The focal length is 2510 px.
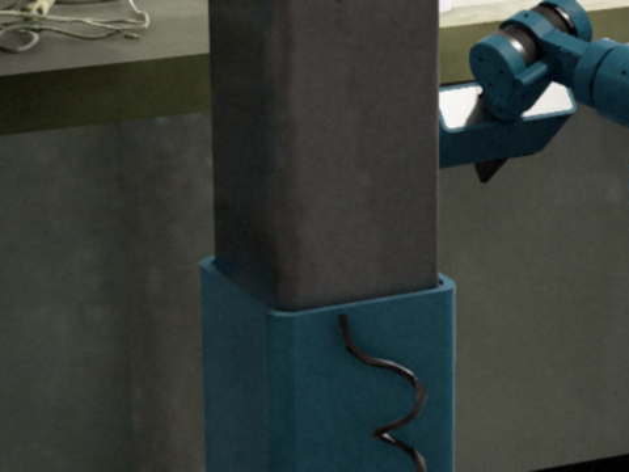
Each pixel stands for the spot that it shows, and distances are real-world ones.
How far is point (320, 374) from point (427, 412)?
92 millimetres

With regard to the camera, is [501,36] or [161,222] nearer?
[501,36]

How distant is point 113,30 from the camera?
101.03 inches

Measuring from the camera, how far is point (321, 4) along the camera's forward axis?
5.330 feet

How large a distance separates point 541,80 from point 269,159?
599 mm

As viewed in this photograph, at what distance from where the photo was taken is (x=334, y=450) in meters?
1.71

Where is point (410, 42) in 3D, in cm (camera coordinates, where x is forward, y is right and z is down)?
(166.0, 6.4, -12.8)

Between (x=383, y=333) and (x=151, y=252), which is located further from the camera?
(x=151, y=252)

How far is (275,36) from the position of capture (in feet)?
5.33

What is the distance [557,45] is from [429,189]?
19.68 inches

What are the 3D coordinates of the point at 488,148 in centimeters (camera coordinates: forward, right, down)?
(238.4, 16.5, -8.3)

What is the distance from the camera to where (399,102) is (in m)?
1.67

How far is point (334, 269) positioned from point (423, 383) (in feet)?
0.36

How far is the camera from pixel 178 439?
311.5 cm

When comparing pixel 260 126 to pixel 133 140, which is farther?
pixel 133 140

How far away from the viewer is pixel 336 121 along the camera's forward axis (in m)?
1.65

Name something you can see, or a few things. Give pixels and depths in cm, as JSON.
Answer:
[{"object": "white wire", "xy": [80, 20], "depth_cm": 258.3}]

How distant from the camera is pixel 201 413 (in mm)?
3018
